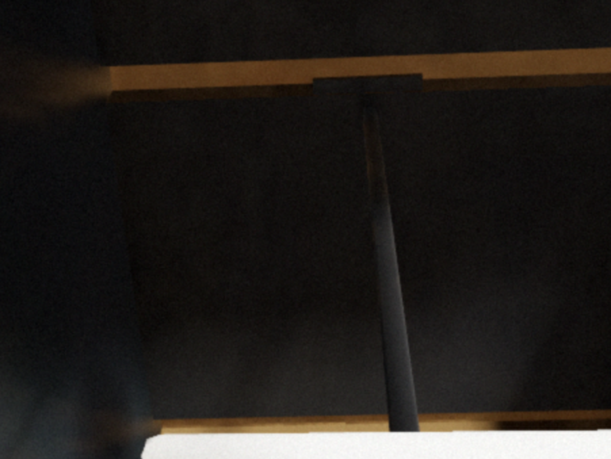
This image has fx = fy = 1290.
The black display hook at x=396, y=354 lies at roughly 16.4 cm from the camera.
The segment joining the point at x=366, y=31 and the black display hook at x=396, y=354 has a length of 15.0 cm.
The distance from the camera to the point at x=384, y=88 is 30.8 cm.
